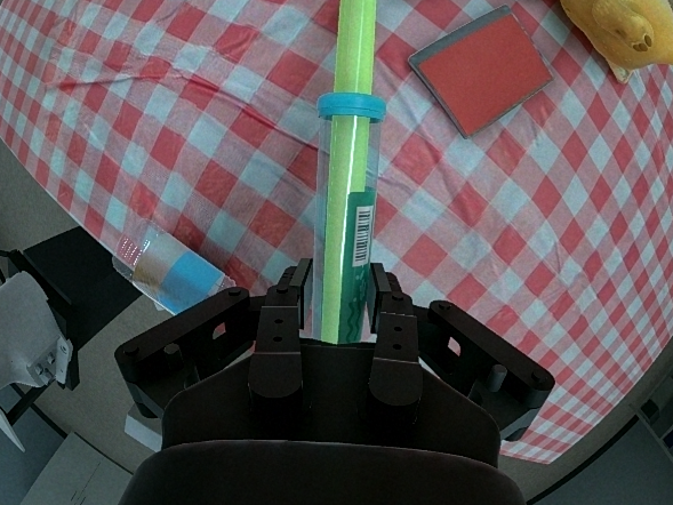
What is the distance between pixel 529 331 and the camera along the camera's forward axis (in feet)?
0.923

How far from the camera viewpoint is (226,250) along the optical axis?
260mm

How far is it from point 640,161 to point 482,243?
0.254m

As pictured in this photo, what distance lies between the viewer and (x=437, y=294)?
0.876 ft

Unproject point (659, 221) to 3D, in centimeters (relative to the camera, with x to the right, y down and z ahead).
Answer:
(44.4, -4.1, 22.5)

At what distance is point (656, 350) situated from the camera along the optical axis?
30.2 centimetres

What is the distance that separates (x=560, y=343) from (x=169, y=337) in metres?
0.407

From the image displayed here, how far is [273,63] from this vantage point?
0.203 meters

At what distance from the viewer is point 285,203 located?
24.4cm

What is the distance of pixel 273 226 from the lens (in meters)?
0.251

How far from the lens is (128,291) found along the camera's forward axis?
0.492 m

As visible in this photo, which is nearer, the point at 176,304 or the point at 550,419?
the point at 176,304

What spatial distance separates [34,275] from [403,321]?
51.8 centimetres

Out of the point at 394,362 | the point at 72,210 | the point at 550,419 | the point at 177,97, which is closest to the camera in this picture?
the point at 394,362

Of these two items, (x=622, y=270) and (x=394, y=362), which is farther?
(x=622, y=270)

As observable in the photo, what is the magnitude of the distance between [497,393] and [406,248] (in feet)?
0.613

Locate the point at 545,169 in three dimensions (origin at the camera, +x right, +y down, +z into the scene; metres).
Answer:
(0.197, -0.077, 0.221)
